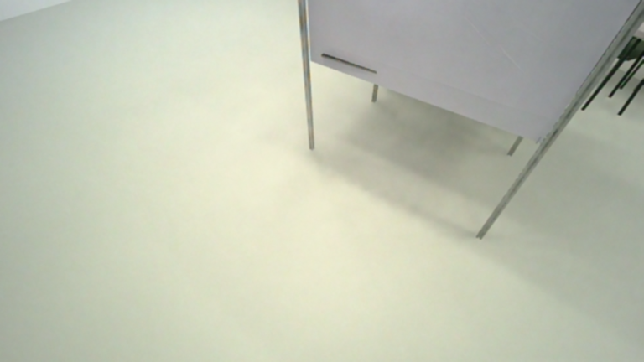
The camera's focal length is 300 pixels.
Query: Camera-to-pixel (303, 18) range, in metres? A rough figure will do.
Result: 1.5
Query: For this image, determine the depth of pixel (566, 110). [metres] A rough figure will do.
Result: 1.1
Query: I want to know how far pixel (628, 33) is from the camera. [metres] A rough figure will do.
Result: 0.8
